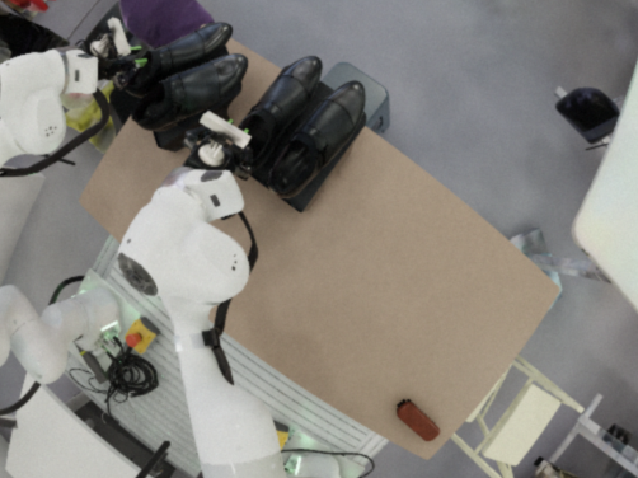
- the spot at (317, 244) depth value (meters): 0.811
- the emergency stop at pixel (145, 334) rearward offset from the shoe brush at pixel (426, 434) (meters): 0.133
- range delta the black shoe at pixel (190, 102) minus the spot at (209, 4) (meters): -1.014
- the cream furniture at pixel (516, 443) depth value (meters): 1.040
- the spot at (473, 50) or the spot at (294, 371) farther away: spot at (473, 50)
